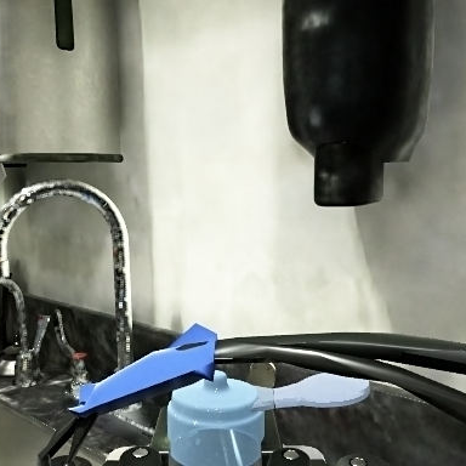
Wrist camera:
[request] How far must the end effector move forward until its tips are level with the faucet spout at pixel (0, 240)? Write numbers in words.
[reply] three hundred eighty-three millimetres
[request] which way to nudge the arm for the faucet spout at pixel (0, 240), left or right
[reply] left
[request] Homework: in the wrist camera image, how far above or below the gripper axis is the faucet spout at pixel (0, 240)? Write numbers in words.
[reply] up by thirty-six millimetres
